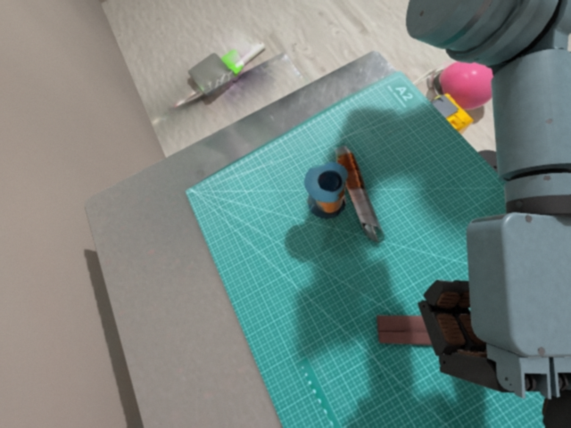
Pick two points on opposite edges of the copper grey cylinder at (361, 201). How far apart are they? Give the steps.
Actual size ≈ 16.8 cm
Edges: (339, 143), (378, 243)
Apparent size = √((378 - 339)² + (243 - 143)²) = 107 px
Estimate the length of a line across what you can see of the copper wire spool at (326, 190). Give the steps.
Actual size ≈ 4.9 cm
Edges: (306, 190), (344, 190)
Apparent size = 344 - 306 = 38 px
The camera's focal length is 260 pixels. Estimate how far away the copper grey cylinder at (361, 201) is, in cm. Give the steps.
Distance from the camera = focal length × actual size / apparent size = 260 × 16.8 / 107 = 40.8 cm
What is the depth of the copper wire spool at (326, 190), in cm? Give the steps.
Distance from the camera = focal length × actual size / apparent size = 260 × 4.9 / 38 = 33.5 cm
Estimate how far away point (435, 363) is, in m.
0.33
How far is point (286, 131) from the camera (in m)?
0.47
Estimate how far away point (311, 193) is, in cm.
34.3
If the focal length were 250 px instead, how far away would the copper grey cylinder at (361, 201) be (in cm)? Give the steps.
Distance from the camera = focal length × actual size / apparent size = 250 × 16.8 / 107 = 39.3 cm
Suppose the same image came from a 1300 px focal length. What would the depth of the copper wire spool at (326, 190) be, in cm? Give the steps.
Distance from the camera = focal length × actual size / apparent size = 1300 × 4.9 / 38 = 167.6 cm
